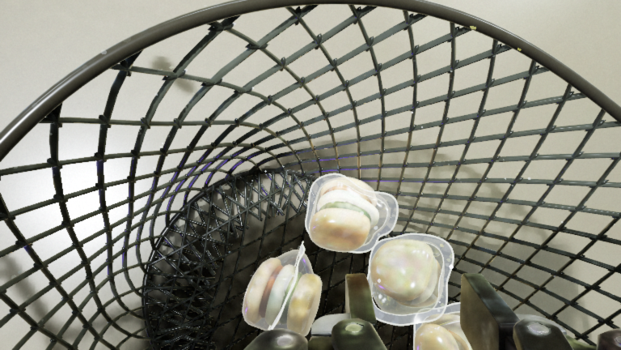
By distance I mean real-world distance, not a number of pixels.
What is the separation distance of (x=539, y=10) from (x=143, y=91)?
215 mm

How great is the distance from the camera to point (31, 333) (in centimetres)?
10.5

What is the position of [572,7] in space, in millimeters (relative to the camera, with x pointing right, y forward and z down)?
(150, 248, -95)

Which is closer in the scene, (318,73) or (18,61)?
(318,73)

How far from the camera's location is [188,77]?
99 millimetres

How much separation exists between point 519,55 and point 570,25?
4.1 cm

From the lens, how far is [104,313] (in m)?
0.145

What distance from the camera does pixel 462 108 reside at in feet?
0.731

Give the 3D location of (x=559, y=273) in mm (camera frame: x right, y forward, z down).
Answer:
(85, 148, 33)

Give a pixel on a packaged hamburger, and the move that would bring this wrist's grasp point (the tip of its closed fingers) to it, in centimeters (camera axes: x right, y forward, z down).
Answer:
(276,291), offset (-5.1, -0.2, -0.3)

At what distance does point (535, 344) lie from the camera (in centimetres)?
10.8

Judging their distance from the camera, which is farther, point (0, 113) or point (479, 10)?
point (479, 10)

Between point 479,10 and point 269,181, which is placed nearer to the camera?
point 269,181

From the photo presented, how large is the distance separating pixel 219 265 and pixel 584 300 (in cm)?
18.5

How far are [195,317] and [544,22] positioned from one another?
0.238 metres

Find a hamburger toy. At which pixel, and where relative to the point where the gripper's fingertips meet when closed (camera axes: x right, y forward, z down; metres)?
(334, 202), offset (-0.029, 0.004, -0.036)

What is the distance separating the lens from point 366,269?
0.200 meters

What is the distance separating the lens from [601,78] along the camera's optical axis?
0.245 metres

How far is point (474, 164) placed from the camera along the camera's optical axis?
22.0 centimetres

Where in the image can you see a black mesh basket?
(93, 68)
